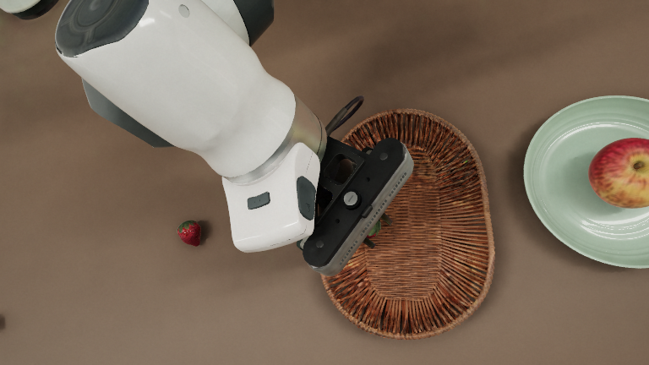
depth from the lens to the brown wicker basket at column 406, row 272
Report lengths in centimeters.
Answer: Roughly 46.3 cm.
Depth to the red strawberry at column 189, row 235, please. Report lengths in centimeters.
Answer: Depth: 52.2 cm.
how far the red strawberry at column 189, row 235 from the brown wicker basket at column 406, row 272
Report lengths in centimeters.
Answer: About 29.6 cm apart.
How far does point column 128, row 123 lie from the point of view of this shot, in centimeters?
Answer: It's 26.9 cm away.
